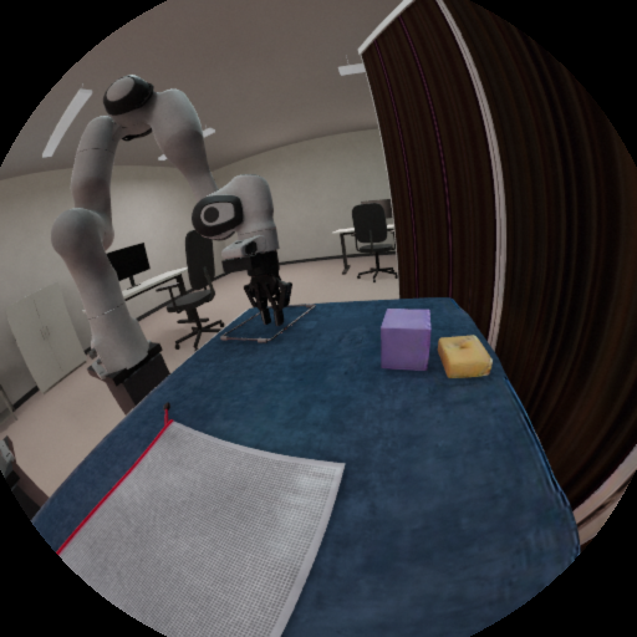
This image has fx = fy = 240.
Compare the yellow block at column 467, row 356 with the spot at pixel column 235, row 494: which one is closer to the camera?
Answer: spot at pixel column 235, row 494
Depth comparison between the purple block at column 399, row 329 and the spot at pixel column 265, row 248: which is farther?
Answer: spot at pixel column 265, row 248
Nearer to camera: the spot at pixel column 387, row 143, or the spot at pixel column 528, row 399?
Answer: spot at pixel column 528, row 399
